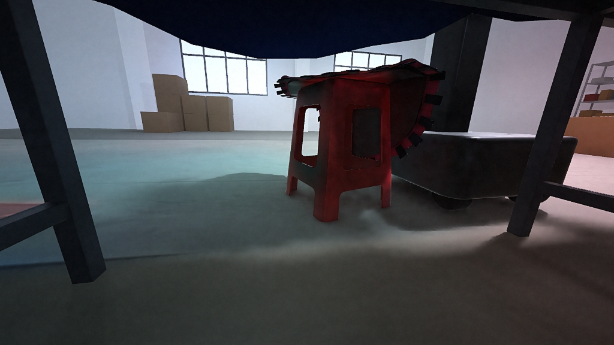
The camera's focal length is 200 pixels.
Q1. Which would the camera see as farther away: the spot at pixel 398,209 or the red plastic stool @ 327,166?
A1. spot at pixel 398,209

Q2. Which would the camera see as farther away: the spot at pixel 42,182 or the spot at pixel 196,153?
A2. spot at pixel 196,153

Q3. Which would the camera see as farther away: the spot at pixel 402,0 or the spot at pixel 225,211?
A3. spot at pixel 225,211

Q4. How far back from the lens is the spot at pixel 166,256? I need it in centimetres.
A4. 53

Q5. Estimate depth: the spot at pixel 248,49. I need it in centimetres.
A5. 48

